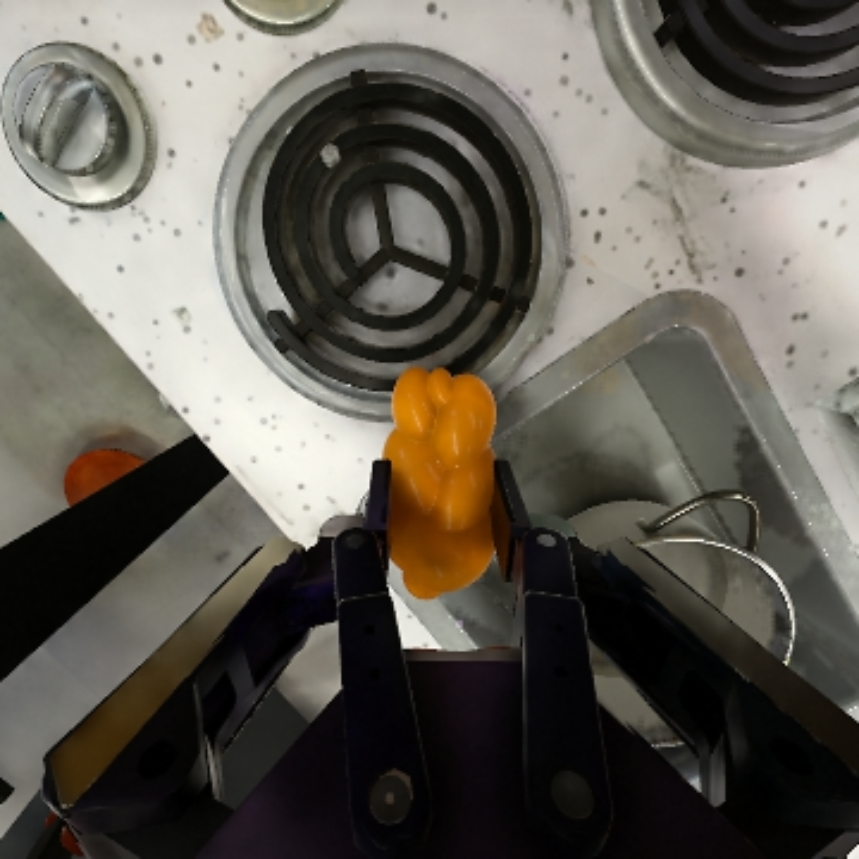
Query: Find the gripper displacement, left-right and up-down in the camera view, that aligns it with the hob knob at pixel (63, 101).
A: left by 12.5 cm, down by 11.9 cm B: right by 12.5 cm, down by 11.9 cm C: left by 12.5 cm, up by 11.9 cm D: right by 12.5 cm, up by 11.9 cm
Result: C: left by 12.5 cm, up by 11.9 cm
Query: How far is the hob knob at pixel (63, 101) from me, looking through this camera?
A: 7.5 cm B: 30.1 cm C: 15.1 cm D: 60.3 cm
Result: C: 15.1 cm
